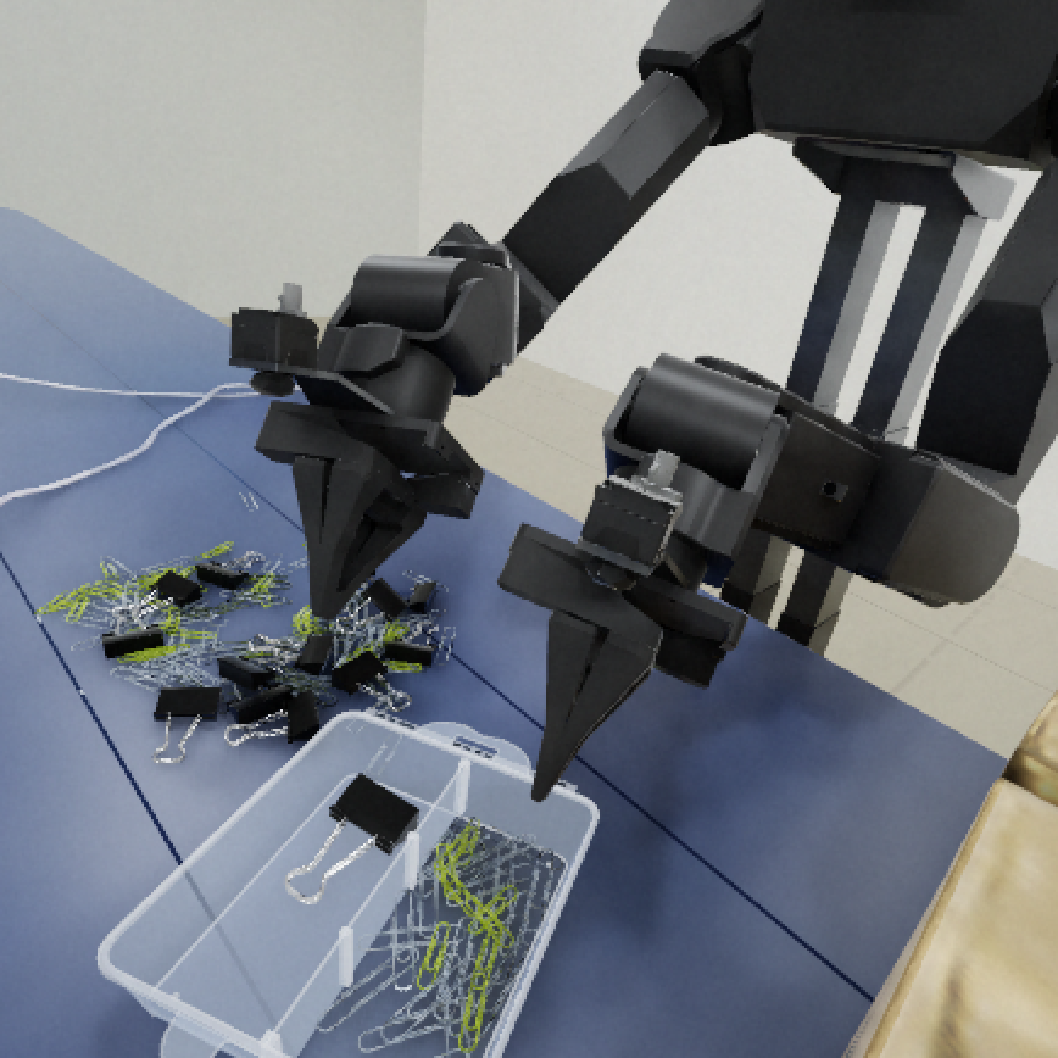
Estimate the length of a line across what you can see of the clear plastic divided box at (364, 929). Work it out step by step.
Physical size ≈ 15.2 cm
Endpoints: (190, 857), (526, 996)
Apparent size = √((526 - 190)² + (996 - 857)²) = 364 px
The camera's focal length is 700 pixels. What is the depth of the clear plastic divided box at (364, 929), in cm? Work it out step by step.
Depth = focal length × physical size / apparent size = 700 × 15.2 / 364 = 29.2 cm
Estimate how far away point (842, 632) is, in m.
2.08
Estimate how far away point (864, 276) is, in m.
0.79
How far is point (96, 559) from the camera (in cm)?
53.4
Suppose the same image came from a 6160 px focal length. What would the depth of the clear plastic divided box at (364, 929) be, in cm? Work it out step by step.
Depth = focal length × physical size / apparent size = 6160 × 15.2 / 364 = 257.2 cm
